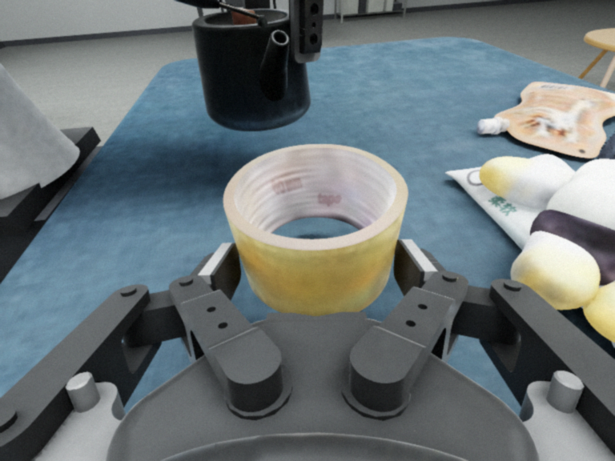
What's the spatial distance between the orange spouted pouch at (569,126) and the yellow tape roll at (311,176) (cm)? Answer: 31.7 centimeters
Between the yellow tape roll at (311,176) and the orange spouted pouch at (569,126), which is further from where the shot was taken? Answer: the orange spouted pouch
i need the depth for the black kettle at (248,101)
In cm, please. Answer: 20.8 centimeters
